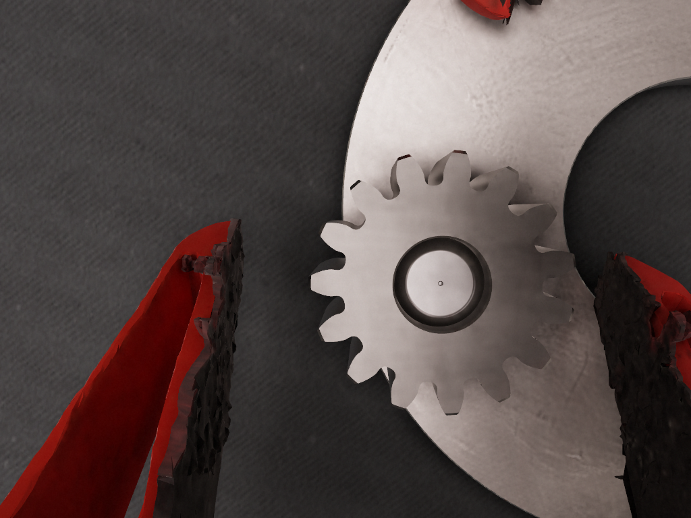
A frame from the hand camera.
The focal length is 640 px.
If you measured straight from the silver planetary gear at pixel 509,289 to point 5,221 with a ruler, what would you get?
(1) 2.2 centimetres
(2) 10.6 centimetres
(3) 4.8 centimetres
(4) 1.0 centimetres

(2)

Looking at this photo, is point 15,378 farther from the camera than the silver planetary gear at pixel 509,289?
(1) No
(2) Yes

(2)

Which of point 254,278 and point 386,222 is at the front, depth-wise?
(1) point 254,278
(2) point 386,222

(2)

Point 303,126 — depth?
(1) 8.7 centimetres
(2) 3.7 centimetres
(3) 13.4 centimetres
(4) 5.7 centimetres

(3)

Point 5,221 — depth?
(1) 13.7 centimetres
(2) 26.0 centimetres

(1)

